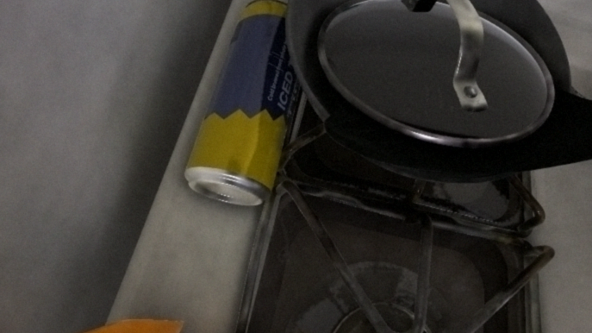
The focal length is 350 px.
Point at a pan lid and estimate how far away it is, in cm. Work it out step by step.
Location: (447, 71)
Edge pixels: (390, 129), (479, 11)
Apparent span = √((479 - 390)² + (129 - 11)²) = 148 px
Physical span ≈ 9.0 cm
Distance from the camera = focal length · physical span / apparent span = 350 · 9.0 / 148 = 21.3 cm
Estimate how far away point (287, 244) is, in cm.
27.4
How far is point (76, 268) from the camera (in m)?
0.219
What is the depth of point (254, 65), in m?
0.235
